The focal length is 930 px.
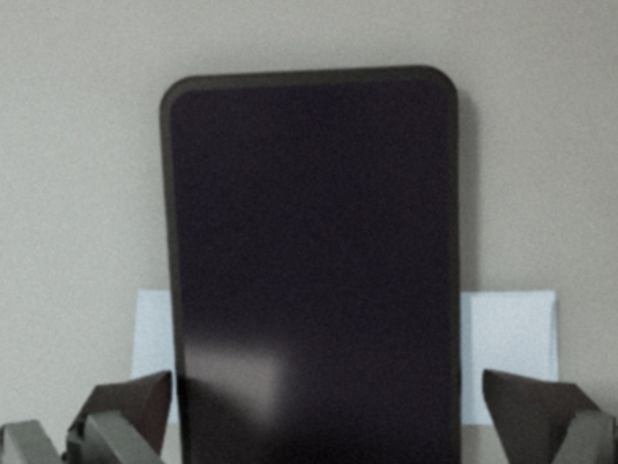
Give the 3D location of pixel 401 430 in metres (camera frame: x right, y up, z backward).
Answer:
(0.022, -0.048, -0.227)

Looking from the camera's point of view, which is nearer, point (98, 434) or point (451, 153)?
point (98, 434)

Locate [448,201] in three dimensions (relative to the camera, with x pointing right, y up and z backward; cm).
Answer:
(3.2, 0.7, -21.8)

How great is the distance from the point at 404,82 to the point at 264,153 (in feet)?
0.12

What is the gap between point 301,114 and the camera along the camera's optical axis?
0.21 m

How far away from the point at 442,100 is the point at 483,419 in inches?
3.26

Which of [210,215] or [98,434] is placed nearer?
[98,434]

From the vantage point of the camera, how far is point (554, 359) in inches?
9.31

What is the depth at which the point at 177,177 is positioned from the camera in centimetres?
21.6

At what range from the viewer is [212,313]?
221 mm

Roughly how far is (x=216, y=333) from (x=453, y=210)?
2.49 inches

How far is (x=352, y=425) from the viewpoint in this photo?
22.6cm

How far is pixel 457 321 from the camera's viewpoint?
0.22 meters

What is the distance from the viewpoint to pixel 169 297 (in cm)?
23.2

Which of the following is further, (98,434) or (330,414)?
(330,414)

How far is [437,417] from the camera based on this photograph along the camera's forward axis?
0.23 m

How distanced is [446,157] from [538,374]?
62 millimetres
